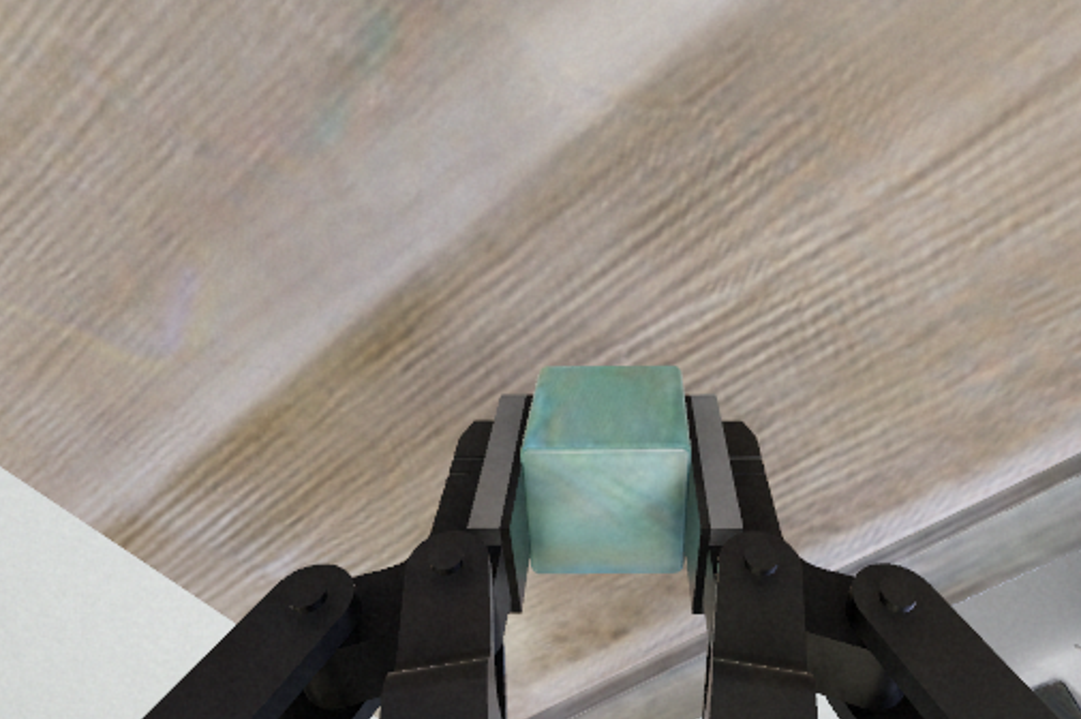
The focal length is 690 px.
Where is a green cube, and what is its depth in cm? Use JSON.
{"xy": [623, 461], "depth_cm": 11.8}
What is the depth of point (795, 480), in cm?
22.6
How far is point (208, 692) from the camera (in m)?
0.085
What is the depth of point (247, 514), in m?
0.235
